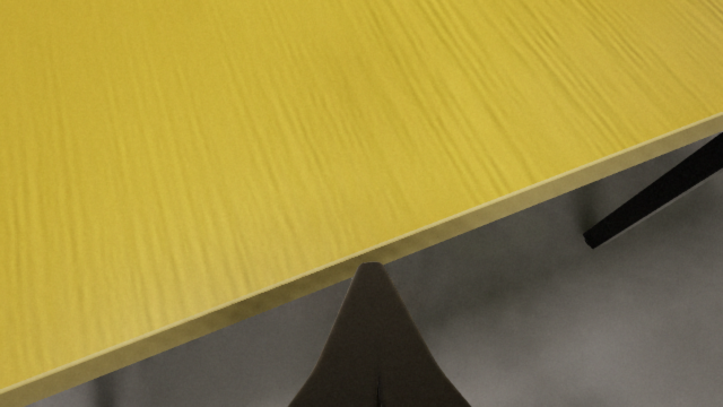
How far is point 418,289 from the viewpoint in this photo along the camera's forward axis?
2.919ft

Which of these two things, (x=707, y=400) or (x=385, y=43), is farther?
(x=707, y=400)

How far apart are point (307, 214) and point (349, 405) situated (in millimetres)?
103

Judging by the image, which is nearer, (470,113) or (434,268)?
(470,113)

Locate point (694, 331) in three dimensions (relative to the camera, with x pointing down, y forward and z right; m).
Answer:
(0.263, 0.859, 0.681)

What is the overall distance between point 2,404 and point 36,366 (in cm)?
2.1

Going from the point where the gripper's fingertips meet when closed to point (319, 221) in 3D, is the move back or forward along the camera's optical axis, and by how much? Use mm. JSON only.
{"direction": "forward", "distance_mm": 56}

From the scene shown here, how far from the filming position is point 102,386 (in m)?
0.81

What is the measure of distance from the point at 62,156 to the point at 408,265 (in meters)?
0.80

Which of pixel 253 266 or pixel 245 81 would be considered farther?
pixel 245 81

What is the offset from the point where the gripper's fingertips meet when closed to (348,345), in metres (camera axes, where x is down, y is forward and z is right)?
(0.002, -0.032, -0.004)

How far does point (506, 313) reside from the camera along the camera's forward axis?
87.1 centimetres

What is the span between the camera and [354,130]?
159 mm

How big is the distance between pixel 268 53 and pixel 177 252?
89mm

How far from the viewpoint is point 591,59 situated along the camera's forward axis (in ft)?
0.58

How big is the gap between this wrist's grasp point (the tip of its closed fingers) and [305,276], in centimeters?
5.4

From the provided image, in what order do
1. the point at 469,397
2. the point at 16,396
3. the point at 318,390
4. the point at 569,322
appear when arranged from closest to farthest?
the point at 318,390
the point at 16,396
the point at 469,397
the point at 569,322

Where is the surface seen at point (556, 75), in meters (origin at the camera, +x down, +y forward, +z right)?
(-0.052, 0.172, 0.080)

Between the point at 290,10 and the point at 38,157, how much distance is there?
0.377 feet

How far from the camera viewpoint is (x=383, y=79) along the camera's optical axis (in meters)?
0.17

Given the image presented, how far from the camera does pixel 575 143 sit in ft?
0.52

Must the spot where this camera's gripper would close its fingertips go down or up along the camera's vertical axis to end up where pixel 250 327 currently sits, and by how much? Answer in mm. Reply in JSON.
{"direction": "down", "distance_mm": 235}

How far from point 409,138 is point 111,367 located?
130 millimetres

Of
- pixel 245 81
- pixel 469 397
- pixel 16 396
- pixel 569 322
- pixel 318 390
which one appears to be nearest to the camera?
pixel 318 390

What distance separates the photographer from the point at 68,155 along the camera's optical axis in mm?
153

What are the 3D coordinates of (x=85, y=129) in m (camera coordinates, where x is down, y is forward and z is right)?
(-0.028, 0.158, -0.104)

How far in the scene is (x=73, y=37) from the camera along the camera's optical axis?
178mm
